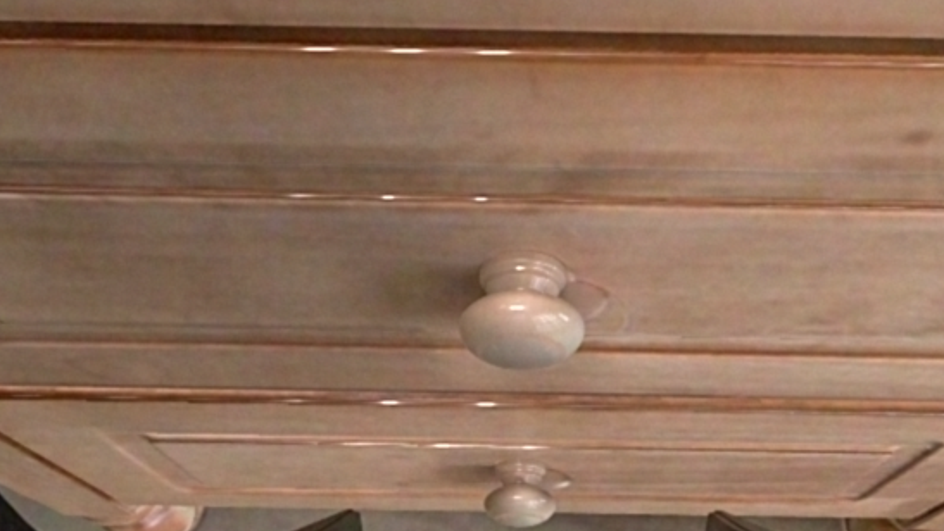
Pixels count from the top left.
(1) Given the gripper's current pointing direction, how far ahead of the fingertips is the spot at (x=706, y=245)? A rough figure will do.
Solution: 4 centimeters.
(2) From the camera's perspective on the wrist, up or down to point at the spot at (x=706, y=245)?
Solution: Up.
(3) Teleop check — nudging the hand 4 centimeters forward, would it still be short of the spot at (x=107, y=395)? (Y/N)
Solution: Y.
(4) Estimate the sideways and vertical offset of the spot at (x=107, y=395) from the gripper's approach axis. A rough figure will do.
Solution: 14 centimeters to the left and 5 centimeters down.
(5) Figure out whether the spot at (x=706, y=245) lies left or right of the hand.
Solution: Right.
